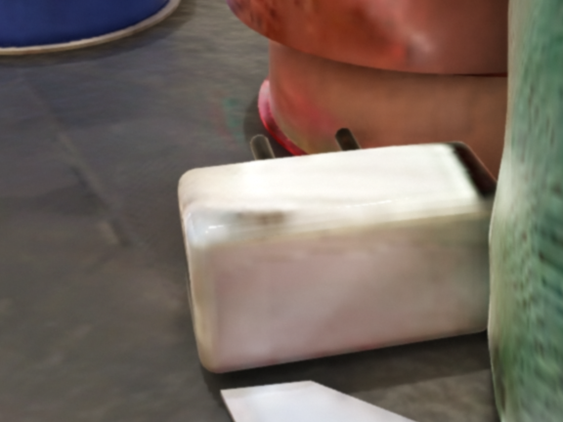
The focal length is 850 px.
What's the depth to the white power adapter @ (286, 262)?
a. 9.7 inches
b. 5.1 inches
b. 5.1 inches
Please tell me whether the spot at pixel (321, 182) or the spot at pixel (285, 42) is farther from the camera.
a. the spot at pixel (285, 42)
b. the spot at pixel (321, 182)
a. the spot at pixel (285, 42)
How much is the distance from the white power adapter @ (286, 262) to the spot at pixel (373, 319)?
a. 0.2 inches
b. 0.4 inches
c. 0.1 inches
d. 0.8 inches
d. 0.8 inches
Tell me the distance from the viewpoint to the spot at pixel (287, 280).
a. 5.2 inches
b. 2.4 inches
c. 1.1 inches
a. 5.2 inches
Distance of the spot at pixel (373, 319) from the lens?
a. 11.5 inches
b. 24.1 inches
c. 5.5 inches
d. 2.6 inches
c. 5.5 inches
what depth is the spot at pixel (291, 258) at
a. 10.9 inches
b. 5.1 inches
b. 5.1 inches
